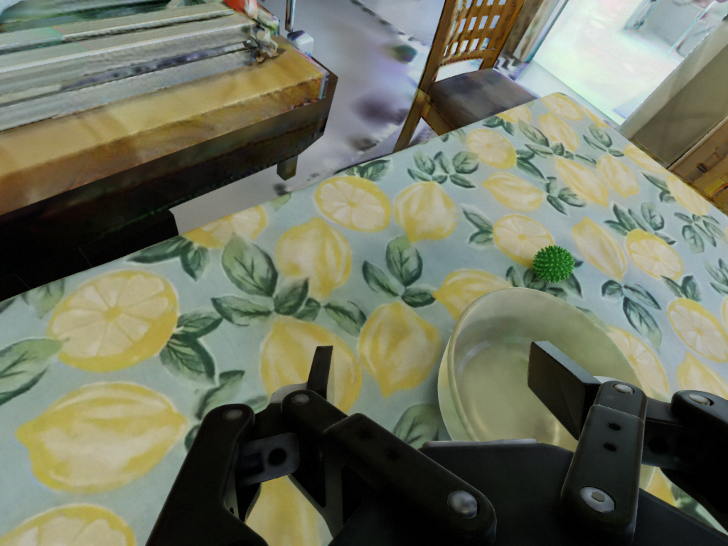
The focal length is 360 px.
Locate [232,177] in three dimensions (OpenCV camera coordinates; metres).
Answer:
(-0.145, -0.106, 0.402)

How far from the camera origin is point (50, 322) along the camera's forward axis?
241 millimetres

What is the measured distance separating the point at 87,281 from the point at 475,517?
295mm

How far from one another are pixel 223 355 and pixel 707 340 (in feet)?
1.596

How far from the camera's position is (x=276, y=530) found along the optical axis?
0.699 feet

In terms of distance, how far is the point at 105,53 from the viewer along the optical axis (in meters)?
0.249

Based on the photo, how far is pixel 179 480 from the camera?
80mm

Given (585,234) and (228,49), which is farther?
(585,234)

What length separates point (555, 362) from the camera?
13.7 centimetres

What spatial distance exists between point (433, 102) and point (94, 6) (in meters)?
0.983

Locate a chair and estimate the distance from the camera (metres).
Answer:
(472,91), 1.121 metres

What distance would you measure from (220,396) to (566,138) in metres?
0.579

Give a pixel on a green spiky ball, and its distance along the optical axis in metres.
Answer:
[547,261], 0.355 metres

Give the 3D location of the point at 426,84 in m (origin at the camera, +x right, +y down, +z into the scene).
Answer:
(0.194, -0.581, 1.122)

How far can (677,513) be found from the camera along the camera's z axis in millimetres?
73

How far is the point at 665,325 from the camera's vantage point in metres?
0.386

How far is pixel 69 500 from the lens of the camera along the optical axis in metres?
0.198

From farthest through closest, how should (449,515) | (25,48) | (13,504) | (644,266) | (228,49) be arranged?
(644,266) → (228,49) → (25,48) → (13,504) → (449,515)

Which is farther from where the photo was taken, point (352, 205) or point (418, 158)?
point (418, 158)
